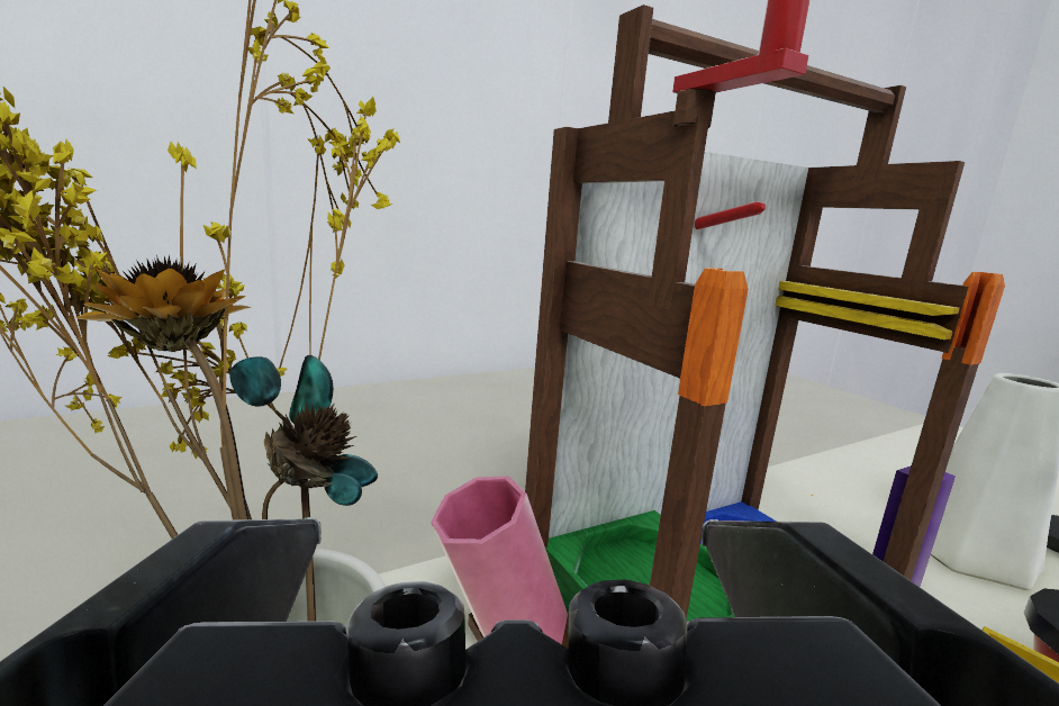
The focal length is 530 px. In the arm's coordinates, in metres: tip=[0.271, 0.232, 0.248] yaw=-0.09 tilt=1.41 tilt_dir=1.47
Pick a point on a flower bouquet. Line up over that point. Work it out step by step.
Flower bouquet: pixel (157, 300)
Going straight down, the gripper lands: below the image
Error right in the image ≈ -0.088 m
Error up in the image ≈ 0.033 m
Image right, in the arm's axes = (cos(yaw), sin(yaw)) = (cos(-0.09), sin(-0.09)) = (0.996, -0.090)
Image up, in the arm's axes = (-sin(yaw), cos(yaw)) = (0.090, 0.996)
Move = error right × image right + error up × image up = -0.088 × (0.996, -0.090) + 0.033 × (0.090, 0.996) = (-0.085, 0.041) m
Goal = tip + move = (0.271, 0.232) + (-0.085, 0.041) = (0.186, 0.273) m
Distance to move = √((-0.085)² + 0.041²) = 0.094 m
Already lined up (within 0.02 m)? 0.094 ≥ 0.02, so no
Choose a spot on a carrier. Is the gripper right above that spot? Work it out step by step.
Carrier: pixel (667, 231)
Going straight down, the gripper lands: below the image
Error right in the image ≈ 0.058 m
Error up in the image ≈ 0.133 m
Image right, in the arm's axes = (cos(yaw), sin(yaw)) = (cos(-0.09), sin(-0.09)) = (0.996, -0.090)
Image up, in the arm's axes = (-sin(yaw), cos(yaw)) = (0.090, 0.996)
Move = error right × image right + error up × image up = 0.058 × (0.996, -0.090) + 0.133 × (0.090, 0.996) = (0.070, 0.127) m
Goal = tip + move = (0.271, 0.232) + (0.070, 0.127) = (0.341, 0.359) m
Distance to move = √(0.070² + 0.127²) = 0.145 m
Lined up (within 0.02 m)? 0.145 ≥ 0.02, so no
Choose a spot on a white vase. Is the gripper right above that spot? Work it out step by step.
White vase: pixel (1017, 435)
Going straight down, the gripper lands: below the image
Error right in the image ≈ 0.357 m
Error up in the image ≈ 0.251 m
Image right, in the arm's axes = (cos(yaw), sin(yaw)) = (cos(-0.09), sin(-0.09)) = (0.996, -0.090)
Image up, in the arm's axes = (-sin(yaw), cos(yaw)) = (0.090, 0.996)
Move = error right × image right + error up × image up = 0.357 × (0.996, -0.090) + 0.251 × (0.090, 0.996) = (0.378, 0.218) m
Goal = tip + move = (0.271, 0.232) + (0.378, 0.218) = (0.649, 0.450) m
Distance to move = √(0.378² + 0.218²) = 0.436 m
Lined up (within 0.02 m)? 0.436 ≥ 0.02, so no
